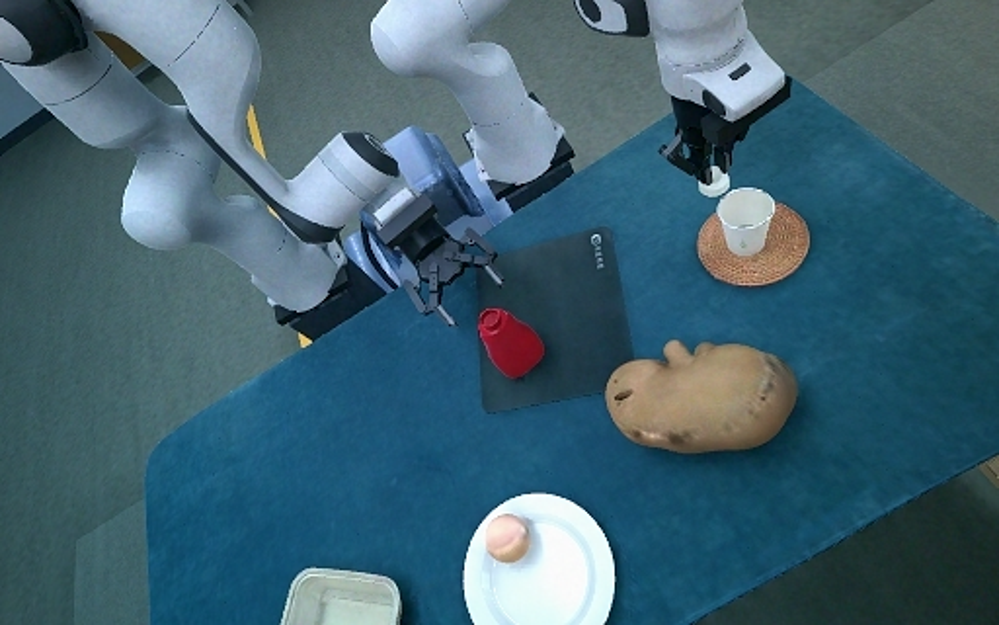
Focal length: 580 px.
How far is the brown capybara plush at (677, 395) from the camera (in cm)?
69.0
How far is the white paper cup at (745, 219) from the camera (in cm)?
84.4
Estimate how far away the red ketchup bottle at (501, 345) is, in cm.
86.4
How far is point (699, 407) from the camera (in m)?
0.697
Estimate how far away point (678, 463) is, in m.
0.776
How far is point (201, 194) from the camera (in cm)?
89.0
